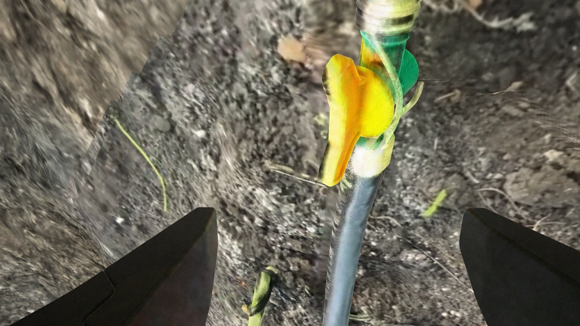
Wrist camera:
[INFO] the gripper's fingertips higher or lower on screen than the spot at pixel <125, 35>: lower
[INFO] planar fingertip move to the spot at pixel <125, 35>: 12.4 cm to the left; 0.6 cm up
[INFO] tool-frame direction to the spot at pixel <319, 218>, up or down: down
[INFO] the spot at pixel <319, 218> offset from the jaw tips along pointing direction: 18.2 cm
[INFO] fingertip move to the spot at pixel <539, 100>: 9.7 cm to the right; 0.0 cm up; 10.4 cm forward
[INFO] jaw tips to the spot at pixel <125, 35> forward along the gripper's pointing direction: 25.0 cm
